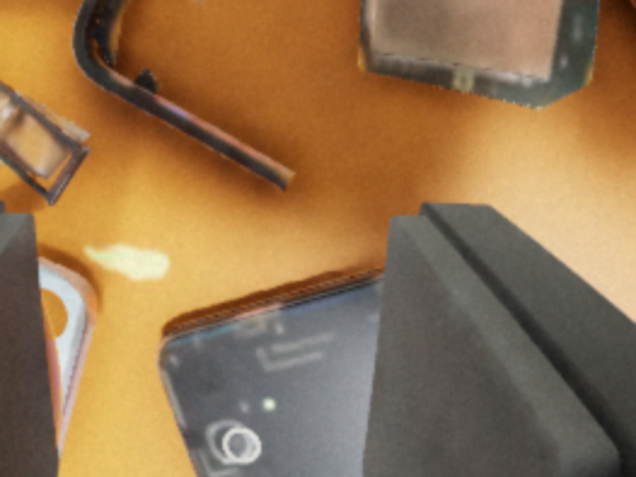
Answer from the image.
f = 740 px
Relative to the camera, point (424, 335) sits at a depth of 53 millimeters.
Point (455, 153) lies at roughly 151 millimeters from the camera.
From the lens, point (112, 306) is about 167 millimeters away.
